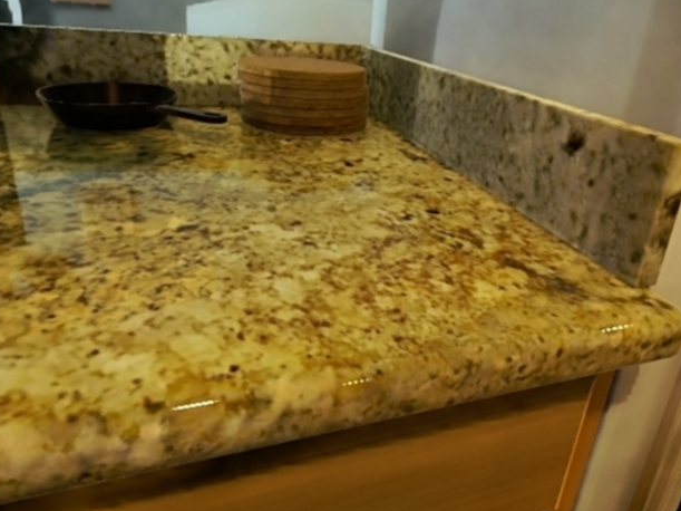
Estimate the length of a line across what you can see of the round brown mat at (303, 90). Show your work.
Actual size ≈ 16.2 cm
Edge pixels: (244, 88), (367, 93)
Size in the image = √((367 − 244)² + (93 − 88)²) = 123 px
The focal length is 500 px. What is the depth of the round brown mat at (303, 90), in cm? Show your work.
Depth = focal length × actual size / size in the image = 500 × 16.2 / 123 = 65.9 cm
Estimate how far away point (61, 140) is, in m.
0.544
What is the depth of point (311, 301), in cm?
29.2
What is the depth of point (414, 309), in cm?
29.3
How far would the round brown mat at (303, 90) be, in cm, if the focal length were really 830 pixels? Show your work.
Depth = focal length × actual size / size in the image = 830 × 16.2 / 123 = 109.3 cm
